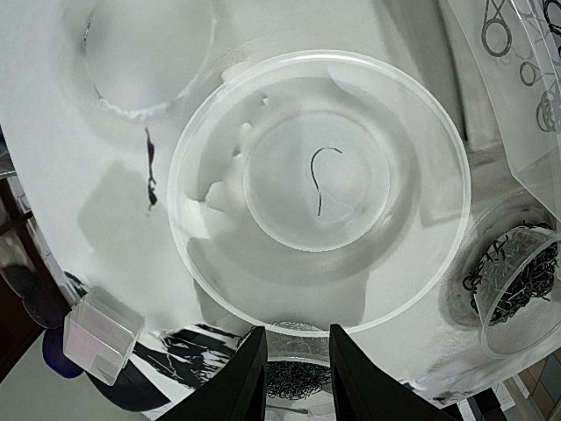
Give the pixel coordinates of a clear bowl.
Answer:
(409, 213)

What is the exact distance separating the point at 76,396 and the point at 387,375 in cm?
194.5

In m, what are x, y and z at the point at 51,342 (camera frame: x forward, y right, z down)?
(0.894, -1.001, 0.578)

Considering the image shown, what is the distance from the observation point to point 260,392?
8.4 cm

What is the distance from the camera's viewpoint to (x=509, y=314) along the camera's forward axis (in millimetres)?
160

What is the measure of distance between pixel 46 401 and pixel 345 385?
183.1cm

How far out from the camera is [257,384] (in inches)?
3.39

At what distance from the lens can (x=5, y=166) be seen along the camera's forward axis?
353mm

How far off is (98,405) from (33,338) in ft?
2.536

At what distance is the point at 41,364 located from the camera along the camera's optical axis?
1.041 metres

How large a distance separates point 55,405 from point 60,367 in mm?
490

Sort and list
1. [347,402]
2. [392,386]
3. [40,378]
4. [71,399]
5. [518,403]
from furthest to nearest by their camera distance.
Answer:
[71,399] > [40,378] > [518,403] > [347,402] > [392,386]

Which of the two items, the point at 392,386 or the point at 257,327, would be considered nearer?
the point at 392,386

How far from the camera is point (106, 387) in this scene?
88.1 cm

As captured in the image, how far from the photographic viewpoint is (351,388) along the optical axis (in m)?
0.062

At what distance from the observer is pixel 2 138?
0.213 metres

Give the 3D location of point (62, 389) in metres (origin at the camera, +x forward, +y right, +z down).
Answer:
(1.087, -1.237, 1.012)

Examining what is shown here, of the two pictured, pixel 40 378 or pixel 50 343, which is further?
pixel 40 378
